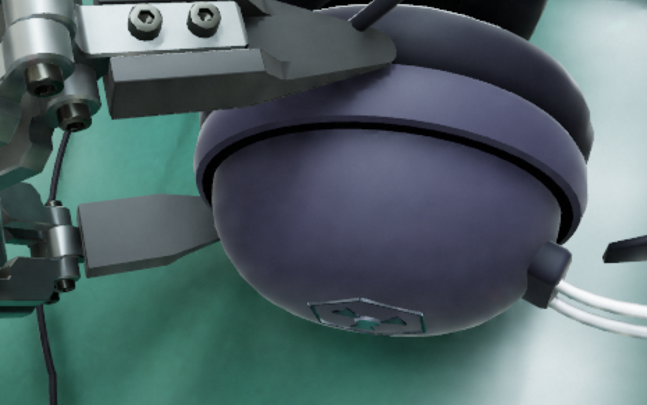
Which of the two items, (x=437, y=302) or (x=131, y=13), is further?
(x=437, y=302)

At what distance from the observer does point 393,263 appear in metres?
0.152

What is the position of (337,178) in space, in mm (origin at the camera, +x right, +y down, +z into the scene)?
(3, -5, 148)

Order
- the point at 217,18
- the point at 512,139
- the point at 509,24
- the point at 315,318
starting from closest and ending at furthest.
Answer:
the point at 217,18 → the point at 512,139 → the point at 315,318 → the point at 509,24

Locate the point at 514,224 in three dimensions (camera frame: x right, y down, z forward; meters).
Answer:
(0.041, 0.005, 0.155)

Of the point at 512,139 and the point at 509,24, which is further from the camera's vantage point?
the point at 509,24

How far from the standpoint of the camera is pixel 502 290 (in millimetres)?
165

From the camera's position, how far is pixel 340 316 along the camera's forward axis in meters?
0.179

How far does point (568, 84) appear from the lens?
0.162m

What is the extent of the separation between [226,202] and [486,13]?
9.7 cm

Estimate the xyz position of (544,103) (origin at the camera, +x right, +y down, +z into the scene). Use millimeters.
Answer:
(49, -22, 159)

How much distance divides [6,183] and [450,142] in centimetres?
8.6

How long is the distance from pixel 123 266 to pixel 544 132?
129mm

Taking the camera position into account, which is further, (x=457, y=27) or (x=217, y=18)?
(x=457, y=27)

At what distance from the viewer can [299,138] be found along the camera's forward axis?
0.153 meters

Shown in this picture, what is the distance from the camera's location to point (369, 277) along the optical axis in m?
0.156

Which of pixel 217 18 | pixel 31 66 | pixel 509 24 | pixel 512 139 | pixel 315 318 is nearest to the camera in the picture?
pixel 31 66

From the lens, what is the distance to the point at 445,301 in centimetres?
16.2

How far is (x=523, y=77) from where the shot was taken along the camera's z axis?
154mm

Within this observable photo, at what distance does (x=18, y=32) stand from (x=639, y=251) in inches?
5.66

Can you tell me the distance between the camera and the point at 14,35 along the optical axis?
9.7 cm

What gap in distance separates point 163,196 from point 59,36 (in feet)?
0.412
